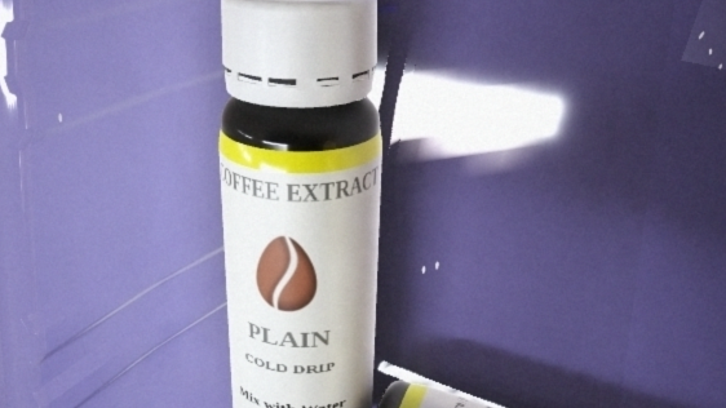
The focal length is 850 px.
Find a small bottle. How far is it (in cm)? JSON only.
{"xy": [315, 183], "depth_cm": 11.5}
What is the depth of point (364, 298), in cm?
12.8
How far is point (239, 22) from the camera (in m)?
0.109
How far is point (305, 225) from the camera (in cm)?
11.7
